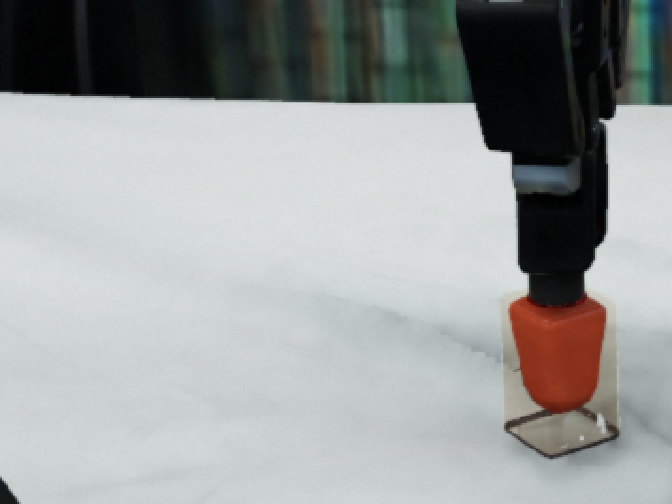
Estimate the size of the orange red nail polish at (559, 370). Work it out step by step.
Real span ≈ 4.5 cm
Endpoints: (557, 305), (562, 456)
Apparent span = sqrt((562 - 557)^2 + (456 - 305)^2) = 151 px
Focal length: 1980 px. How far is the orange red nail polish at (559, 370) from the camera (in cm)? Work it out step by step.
Distance = focal length * real span / apparent span = 1980 * 4.5 / 151 = 59.0 cm
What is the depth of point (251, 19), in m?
1.462
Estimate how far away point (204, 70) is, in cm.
148.4
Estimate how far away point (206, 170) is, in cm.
89.0
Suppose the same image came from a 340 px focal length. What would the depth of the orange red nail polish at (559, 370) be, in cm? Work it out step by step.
Distance = focal length * real span / apparent span = 340 * 4.5 / 151 = 10.1 cm
